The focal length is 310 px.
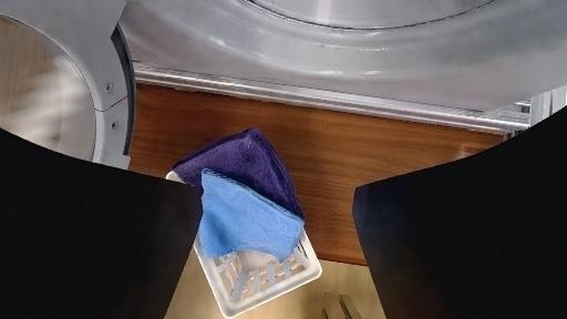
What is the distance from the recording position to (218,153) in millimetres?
265

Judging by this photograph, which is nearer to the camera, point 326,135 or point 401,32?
point 401,32

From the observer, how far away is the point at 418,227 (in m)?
0.06

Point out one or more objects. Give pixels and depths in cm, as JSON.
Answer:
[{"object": "blue cloth", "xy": [232, 207], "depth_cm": 28.4}, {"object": "white basket", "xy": [256, 259], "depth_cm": 34.6}]

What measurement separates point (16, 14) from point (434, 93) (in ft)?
0.99

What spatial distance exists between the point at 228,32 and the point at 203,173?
0.12 meters

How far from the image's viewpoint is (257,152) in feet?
0.85

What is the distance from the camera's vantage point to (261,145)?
26.4cm

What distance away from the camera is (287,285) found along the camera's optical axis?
29.3 centimetres

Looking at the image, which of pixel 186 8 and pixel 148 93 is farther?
pixel 148 93

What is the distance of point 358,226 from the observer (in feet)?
0.33

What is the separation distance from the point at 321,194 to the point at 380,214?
0.28 metres

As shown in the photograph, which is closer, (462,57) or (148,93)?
(462,57)

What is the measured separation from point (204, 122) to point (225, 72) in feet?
0.24

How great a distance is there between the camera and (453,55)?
0.778 feet

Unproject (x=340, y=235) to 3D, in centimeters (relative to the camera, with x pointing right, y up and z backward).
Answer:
(6.5, -8.6, -35.0)

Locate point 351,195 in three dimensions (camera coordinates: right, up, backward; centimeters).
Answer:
(7.8, -4.1, -35.4)

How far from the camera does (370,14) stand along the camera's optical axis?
260 millimetres
